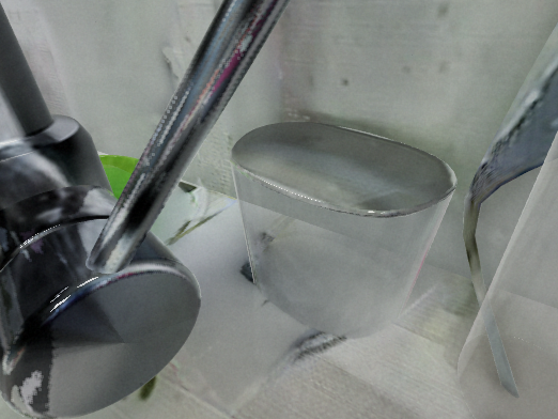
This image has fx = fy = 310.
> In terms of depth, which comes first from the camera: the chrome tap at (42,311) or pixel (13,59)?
The chrome tap at (42,311).
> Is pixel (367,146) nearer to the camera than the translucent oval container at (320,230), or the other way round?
The translucent oval container at (320,230).
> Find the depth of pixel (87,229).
Around 3.1 inches.
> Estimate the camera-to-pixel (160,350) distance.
Around 3.4 inches.
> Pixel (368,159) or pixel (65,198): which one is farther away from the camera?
Pixel (368,159).
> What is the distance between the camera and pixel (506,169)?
Around 3.9 inches.
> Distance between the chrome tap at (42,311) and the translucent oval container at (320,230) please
Around 3.0 inches.
